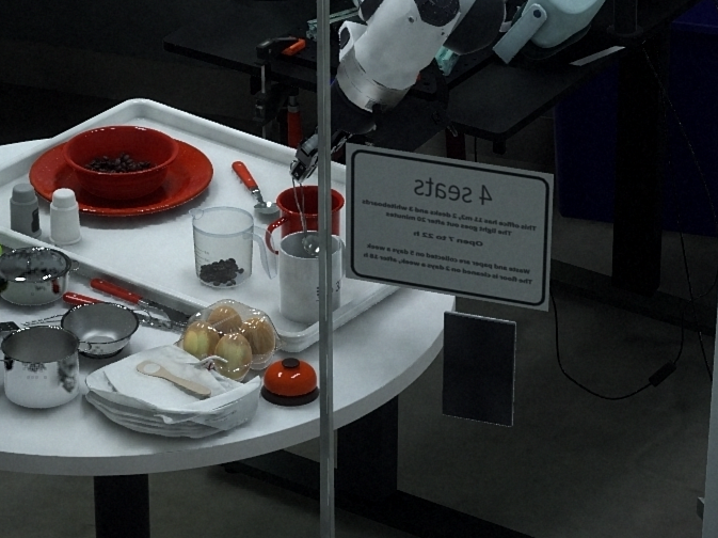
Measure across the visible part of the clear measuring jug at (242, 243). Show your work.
Actual size ≈ 10.7 cm
Endpoints: (194, 250), (272, 240)
Size in the image = √((272 - 194)² + (250 - 240)²) = 79 px
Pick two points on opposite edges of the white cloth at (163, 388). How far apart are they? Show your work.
Actual size ≈ 22.1 cm
Endpoints: (87, 376), (258, 404)
Size in the image = √((258 - 87)² + (404 - 376)²) = 173 px
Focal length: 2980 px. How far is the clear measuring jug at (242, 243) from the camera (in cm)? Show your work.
Distance from the camera = focal length · actual size / size in the image = 2980 · 10.7 / 79 = 403.6 cm
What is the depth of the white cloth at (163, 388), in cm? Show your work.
Distance from the camera = focal length · actual size / size in the image = 2980 · 22.1 / 173 = 380.7 cm
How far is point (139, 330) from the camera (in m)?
3.844
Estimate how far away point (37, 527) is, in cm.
475.8
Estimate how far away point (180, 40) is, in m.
4.505
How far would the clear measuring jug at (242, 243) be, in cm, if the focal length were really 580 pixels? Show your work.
Distance from the camera = focal length · actual size / size in the image = 580 · 10.7 / 79 = 78.6 cm
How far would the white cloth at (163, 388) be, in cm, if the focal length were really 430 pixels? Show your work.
Distance from the camera = focal length · actual size / size in the image = 430 · 22.1 / 173 = 54.9 cm
